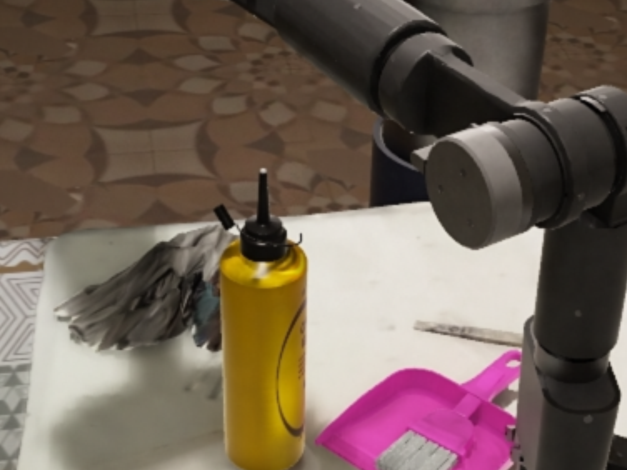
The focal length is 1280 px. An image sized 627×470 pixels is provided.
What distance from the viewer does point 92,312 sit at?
1.10 meters

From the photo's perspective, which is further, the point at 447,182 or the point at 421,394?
the point at 421,394

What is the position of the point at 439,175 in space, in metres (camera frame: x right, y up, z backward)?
(0.061, 0.028, -0.615)

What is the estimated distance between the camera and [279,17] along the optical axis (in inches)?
29.76

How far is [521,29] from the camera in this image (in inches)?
47.85

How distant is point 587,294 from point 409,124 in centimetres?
13.1

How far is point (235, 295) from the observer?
2.849 feet

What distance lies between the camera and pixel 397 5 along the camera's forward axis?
0.70 m

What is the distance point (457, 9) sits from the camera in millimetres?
1194

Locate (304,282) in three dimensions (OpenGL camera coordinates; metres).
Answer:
(-0.006, -0.033, -0.878)

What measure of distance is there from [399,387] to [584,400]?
13.59 inches

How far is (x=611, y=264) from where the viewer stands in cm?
65.8

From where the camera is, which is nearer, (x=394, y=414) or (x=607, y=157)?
(x=607, y=157)

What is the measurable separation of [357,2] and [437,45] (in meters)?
0.06

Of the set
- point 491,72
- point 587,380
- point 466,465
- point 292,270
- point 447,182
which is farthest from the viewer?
point 491,72

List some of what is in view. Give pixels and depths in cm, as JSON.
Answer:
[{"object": "pink dustpan", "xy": [367, 414], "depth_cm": 100.9}, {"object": "yellow glue bottle", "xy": [254, 412], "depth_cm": 92.1}, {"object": "crumpled grey rag", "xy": [99, 314], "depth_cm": 109.2}]

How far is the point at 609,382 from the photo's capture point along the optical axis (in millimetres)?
708

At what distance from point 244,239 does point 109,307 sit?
0.27 metres
